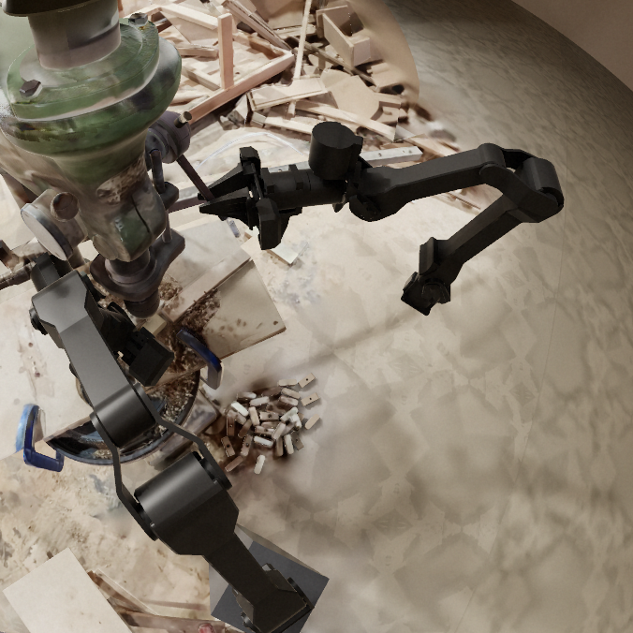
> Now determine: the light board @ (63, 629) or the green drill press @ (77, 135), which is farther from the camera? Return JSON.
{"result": "light board"}
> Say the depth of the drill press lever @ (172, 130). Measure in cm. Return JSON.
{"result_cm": 42.7}
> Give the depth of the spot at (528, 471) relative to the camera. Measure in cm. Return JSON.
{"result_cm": 152.9}
